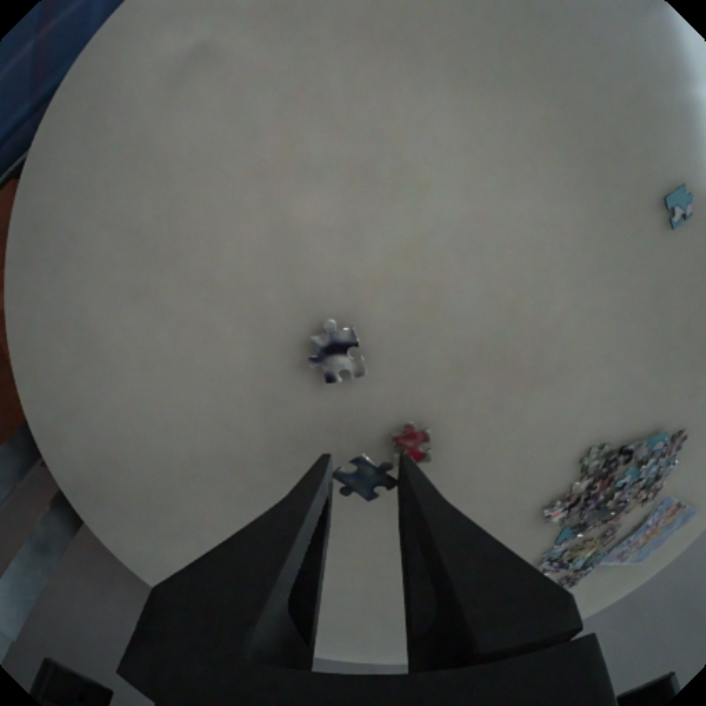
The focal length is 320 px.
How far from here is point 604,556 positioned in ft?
0.65

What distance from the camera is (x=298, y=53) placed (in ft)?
0.24

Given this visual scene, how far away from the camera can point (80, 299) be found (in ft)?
0.36

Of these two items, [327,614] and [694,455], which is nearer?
[694,455]

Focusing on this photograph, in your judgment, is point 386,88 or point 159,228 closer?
point 386,88

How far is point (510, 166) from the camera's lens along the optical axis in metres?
0.09

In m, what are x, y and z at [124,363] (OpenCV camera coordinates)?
(-0.105, 0.005, 0.124)

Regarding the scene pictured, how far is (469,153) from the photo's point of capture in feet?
0.28

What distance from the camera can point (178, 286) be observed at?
0.11 metres

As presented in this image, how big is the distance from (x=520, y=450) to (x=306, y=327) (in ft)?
0.37

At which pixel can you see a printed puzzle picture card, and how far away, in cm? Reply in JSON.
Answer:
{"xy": [672, 508], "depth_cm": 17.0}

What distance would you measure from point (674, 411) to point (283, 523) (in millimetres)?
221

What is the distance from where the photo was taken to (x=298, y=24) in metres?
0.07

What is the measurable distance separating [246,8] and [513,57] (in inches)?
3.73

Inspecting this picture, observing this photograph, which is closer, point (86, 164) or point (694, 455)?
point (86, 164)

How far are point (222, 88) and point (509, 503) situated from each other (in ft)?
0.76

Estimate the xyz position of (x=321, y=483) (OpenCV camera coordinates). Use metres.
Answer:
(-0.008, 0.035, 0.083)

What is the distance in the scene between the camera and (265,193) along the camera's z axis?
3.72 inches
